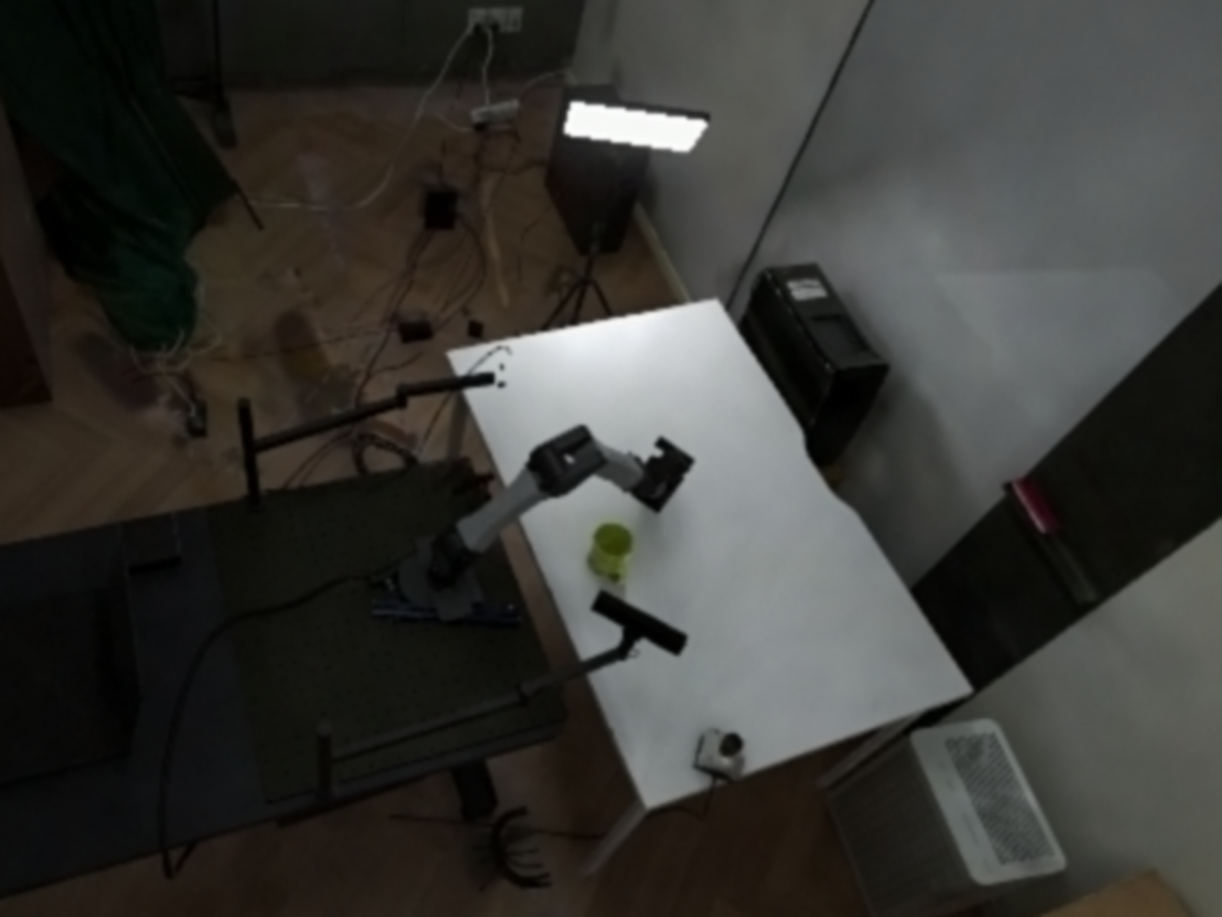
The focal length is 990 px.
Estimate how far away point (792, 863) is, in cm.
258.9
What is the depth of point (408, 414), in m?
3.297
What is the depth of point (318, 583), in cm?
205.5
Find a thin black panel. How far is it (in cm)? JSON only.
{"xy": [65, 703], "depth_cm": 183.4}
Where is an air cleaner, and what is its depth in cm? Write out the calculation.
Position in the image: (912, 816)
Endpoints: (908, 733), (974, 905)
Apparent size = √((974 - 908)² + (905 - 733)²) = 184 px
Actual size ≈ 45.8 cm
Distance from the camera = focal length × actual size / apparent size = 990 × 45.8 / 184 = 246.4 cm
